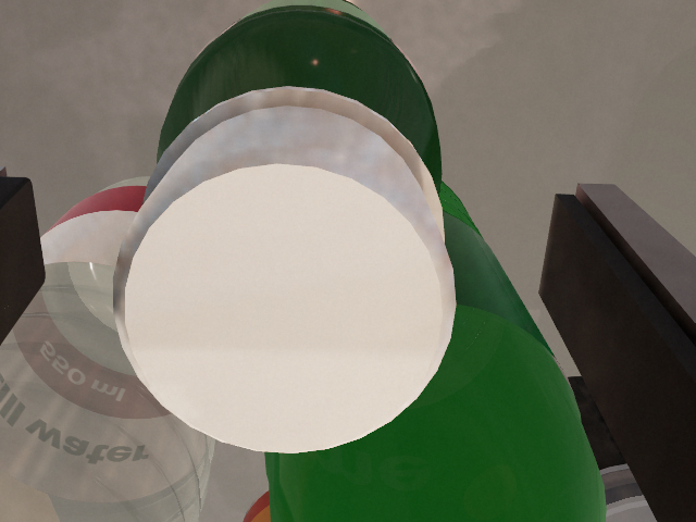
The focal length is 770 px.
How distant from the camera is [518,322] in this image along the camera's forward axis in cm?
12.7

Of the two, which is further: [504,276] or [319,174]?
[504,276]

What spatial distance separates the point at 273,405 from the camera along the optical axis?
0.069 meters

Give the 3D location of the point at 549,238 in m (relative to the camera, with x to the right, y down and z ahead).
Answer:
(0.022, -0.002, 0.083)

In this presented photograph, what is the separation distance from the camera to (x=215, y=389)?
6.8 cm

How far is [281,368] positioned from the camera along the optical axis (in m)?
0.067

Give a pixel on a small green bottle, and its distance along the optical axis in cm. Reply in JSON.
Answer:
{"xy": [309, 117], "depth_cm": 7.2}

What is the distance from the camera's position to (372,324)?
0.066 m

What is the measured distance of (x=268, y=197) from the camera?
0.202 feet

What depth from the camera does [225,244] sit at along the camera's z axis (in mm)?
63

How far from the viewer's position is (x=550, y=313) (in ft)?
0.270

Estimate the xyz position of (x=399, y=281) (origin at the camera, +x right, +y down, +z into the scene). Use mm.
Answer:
(4, 2, 65)

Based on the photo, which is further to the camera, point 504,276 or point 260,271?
point 504,276

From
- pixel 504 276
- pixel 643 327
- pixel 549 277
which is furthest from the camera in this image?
pixel 504 276

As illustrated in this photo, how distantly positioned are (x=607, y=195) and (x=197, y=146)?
1.65 inches

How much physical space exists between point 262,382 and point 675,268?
37 millimetres
